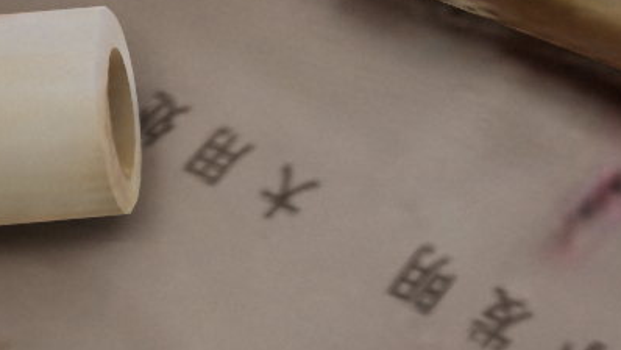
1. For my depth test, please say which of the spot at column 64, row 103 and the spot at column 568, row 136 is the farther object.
The spot at column 568, row 136, it's more distant.
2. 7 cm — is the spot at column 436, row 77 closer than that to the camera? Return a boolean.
False
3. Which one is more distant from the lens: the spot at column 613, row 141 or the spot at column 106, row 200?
My answer is the spot at column 613, row 141.
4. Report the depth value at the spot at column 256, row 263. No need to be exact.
Estimated at 13 cm.
